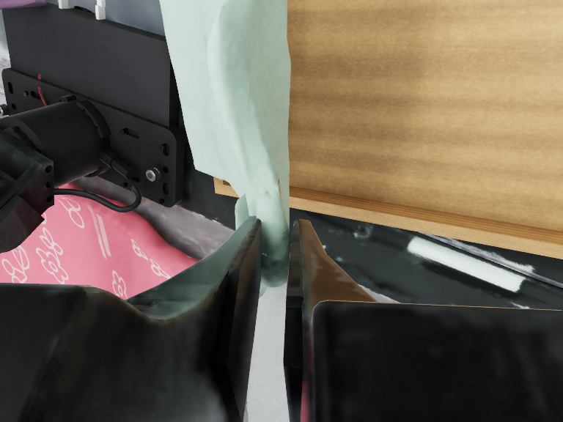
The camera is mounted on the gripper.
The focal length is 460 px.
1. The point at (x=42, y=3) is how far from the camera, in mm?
The camera is 360 millimetres from the point at (x=42, y=3).
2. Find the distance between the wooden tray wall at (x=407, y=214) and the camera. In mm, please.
Looks like 280 millimetres.
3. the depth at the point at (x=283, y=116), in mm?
Close to 183 millimetres.
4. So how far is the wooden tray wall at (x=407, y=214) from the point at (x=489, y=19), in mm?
Estimated: 113 millimetres.
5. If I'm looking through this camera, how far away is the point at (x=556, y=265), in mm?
It's 270 millimetres away.
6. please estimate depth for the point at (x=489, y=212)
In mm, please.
It's about 268 millimetres away.
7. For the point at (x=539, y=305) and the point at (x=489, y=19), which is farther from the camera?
the point at (x=539, y=305)
